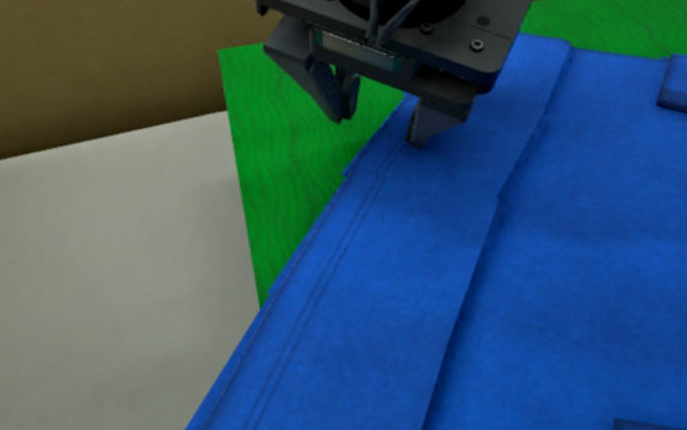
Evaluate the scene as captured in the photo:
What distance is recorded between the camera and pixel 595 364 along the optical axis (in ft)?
0.878

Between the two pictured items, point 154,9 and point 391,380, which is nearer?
point 391,380

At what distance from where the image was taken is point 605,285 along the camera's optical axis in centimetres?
29.6

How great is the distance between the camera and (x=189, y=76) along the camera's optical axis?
1.937ft

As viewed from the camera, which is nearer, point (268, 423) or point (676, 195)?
point (268, 423)

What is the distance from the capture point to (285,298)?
288 mm

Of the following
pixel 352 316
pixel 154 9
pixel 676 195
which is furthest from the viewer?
pixel 154 9

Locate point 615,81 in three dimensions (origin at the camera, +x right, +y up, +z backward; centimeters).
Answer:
(15.8, 7.7, -40.7)

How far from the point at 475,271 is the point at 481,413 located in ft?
0.219

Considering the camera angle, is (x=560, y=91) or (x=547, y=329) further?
(x=560, y=91)

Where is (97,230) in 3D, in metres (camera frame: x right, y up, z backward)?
(-0.174, -0.011, -0.491)

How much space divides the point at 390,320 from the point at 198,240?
236 millimetres

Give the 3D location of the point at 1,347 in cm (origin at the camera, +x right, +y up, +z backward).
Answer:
(-20.7, -8.0, -41.9)

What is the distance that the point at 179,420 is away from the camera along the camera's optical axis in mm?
378

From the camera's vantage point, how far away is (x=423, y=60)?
263 mm

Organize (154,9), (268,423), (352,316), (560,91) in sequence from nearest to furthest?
(268,423) → (352,316) → (560,91) → (154,9)

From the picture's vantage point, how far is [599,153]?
1.179ft

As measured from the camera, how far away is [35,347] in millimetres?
418

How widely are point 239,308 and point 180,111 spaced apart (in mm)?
244

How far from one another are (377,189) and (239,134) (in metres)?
0.101

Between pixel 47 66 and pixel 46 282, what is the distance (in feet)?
0.618

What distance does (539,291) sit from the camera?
0.968 ft

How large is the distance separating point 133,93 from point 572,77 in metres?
0.356
